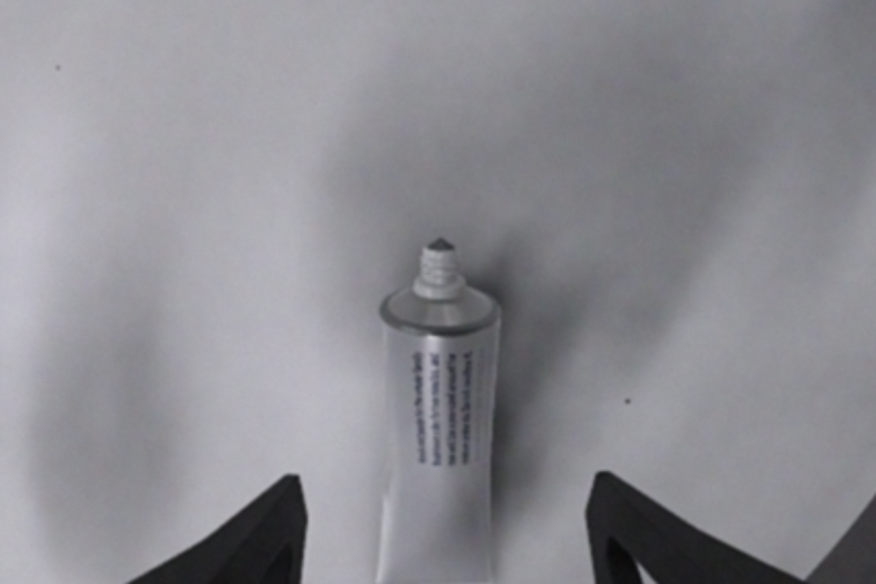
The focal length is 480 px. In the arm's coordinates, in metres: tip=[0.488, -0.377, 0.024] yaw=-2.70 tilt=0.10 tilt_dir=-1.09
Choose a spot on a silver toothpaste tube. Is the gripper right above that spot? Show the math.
Silver toothpaste tube: pixel (442, 511)
Where the gripper would land: (444, 423)
Error right in the picture ≈ 0.000 m
Error up in the picture ≈ -0.040 m
Picture right, in the arm's axes = (cos(yaw), sin(yaw)) = (cos(-2.70), sin(-2.70)) = (-0.904, -0.427)
Picture up, in the arm's axes = (-sin(yaw), cos(yaw)) = (0.427, -0.904)
Move = error right · picture right + error up · picture up = 0.000 · (-0.904, -0.427) + (-0.040) · (0.427, -0.904) = (-0.017, 0.036) m
Goal = tip + move = (0.488, -0.377) + (-0.017, 0.036) = (0.471, -0.341) m
Distance to move = √((-0.017)² + 0.036²) = 0.040 m
Lined up (within 0.02 m)? 0.040 ≥ 0.02, so no
